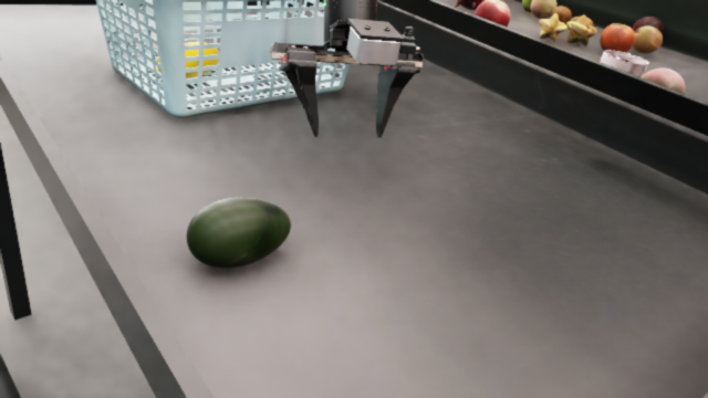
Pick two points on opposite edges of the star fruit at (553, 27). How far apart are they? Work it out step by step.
Actual span ≈ 6.4 cm
Edge pixels: (553, 14), (553, 41)
Span in the image = 41 − 14 = 27 px
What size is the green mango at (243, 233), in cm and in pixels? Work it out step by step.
Actual span ≈ 9.5 cm
Edge pixels: (187, 233), (289, 233)
Span in the image = 289 − 187 = 102 px
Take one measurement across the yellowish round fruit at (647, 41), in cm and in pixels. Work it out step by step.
Actual span ≈ 6.6 cm
Edge pixels: (647, 26), (647, 54)
Span in the image = 54 − 26 = 28 px
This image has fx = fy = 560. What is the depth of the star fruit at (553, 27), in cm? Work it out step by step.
Depth = focal length × actual span / span in the image = 560 × 6.4 / 27 = 132.7 cm
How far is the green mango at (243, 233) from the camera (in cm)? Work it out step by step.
Depth = focal length × actual span / span in the image = 560 × 9.5 / 102 = 52.2 cm
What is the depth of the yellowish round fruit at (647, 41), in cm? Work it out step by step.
Depth = focal length × actual span / span in the image = 560 × 6.6 / 28 = 132.0 cm
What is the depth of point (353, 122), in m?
0.883
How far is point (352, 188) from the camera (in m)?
0.700
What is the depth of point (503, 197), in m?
0.743
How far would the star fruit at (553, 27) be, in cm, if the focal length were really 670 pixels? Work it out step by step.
Depth = focal length × actual span / span in the image = 670 × 6.4 / 27 = 158.8 cm
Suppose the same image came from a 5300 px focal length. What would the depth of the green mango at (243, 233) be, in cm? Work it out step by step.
Depth = focal length × actual span / span in the image = 5300 × 9.5 / 102 = 493.6 cm
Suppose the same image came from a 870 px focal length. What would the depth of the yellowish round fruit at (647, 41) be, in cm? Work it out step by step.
Depth = focal length × actual span / span in the image = 870 × 6.6 / 28 = 205.1 cm
